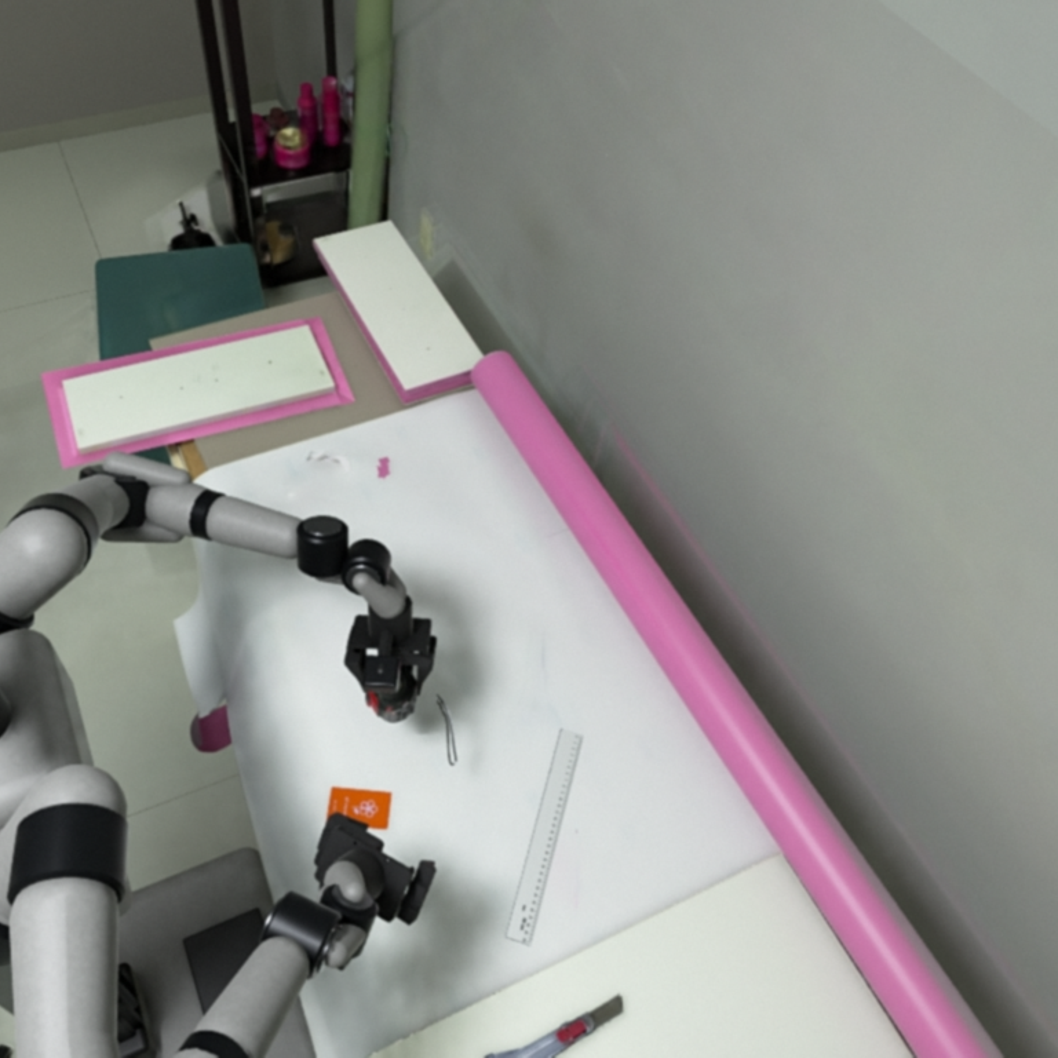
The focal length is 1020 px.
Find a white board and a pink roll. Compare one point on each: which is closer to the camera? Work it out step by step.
White board: pixel (186, 390), depth: about 184.6 cm
Pink roll: pixel (725, 703), depth: about 145.4 cm
Compare the depths: 145.4 < 184.6
Closer: pink roll
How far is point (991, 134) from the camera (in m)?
1.137
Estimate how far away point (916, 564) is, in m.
1.463
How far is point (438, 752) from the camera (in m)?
1.476
